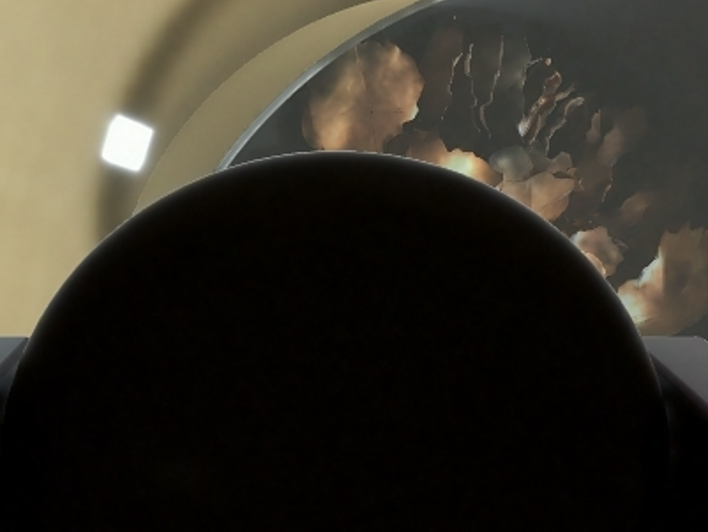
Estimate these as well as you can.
<question>In this picture, how far from the camera is the spot at pixel (20, 350)? (Unit: centimetres)</question>
<answer>roughly 8.7 cm</answer>
<question>Range to the spot at pixel (283, 214)? (Unit: centimetres)</question>
<answer>roughly 7.5 cm</answer>
<question>Estimate depth: the spot at pixel (346, 370). (Unit: centimetres)</question>
<answer>roughly 7.9 cm</answer>
<question>distance camera the spot at pixel (417, 479)
(Unit: centimetres)</question>
<answer>roughly 8.1 cm</answer>
